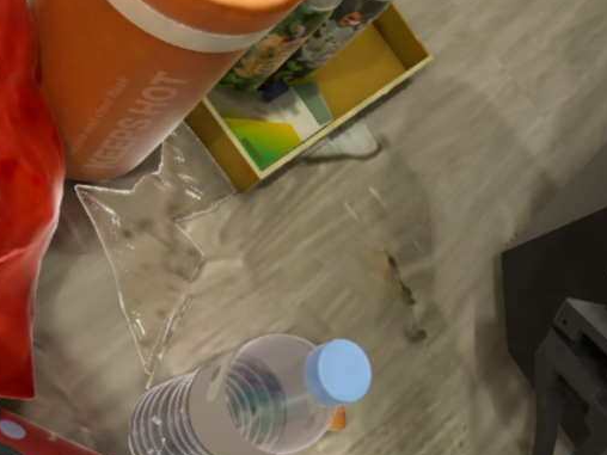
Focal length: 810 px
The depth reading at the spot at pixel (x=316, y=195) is 67.4 cm.
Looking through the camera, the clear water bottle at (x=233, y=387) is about 39.9 cm away.
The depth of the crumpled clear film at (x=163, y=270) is 55.6 cm.
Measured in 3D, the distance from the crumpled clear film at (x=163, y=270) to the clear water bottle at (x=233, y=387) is 17.6 cm.
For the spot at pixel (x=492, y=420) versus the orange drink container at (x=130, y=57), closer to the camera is the orange drink container at (x=130, y=57).
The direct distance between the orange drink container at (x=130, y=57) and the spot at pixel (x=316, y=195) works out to 27.5 cm.
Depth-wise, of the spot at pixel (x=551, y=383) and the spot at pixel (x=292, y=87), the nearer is the spot at pixel (x=551, y=383).
